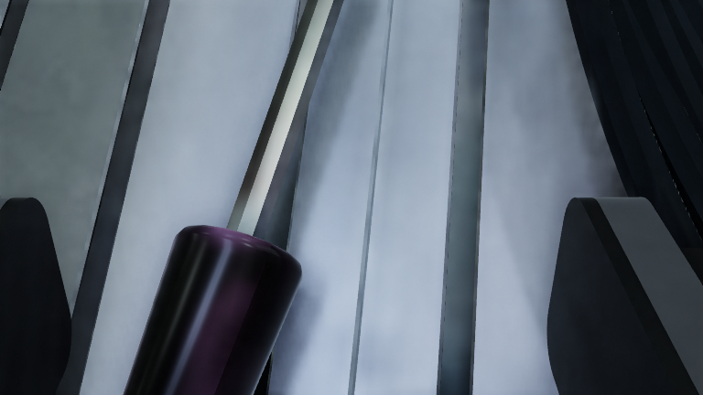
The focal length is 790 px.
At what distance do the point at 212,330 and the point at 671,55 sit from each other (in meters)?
0.069

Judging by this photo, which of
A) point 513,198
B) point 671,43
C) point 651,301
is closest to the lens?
point 651,301

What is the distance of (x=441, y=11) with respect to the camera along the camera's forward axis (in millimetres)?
140

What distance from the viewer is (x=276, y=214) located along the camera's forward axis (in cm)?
13.1

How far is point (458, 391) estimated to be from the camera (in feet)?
0.376

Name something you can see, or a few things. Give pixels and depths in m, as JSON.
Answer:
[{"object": "screwdriver", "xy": [242, 306], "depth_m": 0.104}]

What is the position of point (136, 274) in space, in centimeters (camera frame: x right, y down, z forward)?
(-3.5, 1.3, 12.9)

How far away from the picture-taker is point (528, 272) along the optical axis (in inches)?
4.69

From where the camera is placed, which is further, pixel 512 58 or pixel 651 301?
pixel 512 58

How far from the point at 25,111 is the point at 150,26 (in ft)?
0.092

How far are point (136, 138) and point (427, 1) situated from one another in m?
0.057

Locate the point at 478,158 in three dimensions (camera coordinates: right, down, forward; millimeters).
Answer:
(21, -6, 129)

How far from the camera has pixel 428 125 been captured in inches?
5.19

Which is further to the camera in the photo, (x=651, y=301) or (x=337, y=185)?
(x=337, y=185)

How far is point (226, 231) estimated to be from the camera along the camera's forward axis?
0.349 feet

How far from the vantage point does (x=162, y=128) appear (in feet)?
0.460

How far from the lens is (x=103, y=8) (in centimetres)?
15.3

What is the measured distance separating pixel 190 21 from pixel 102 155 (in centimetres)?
3.0
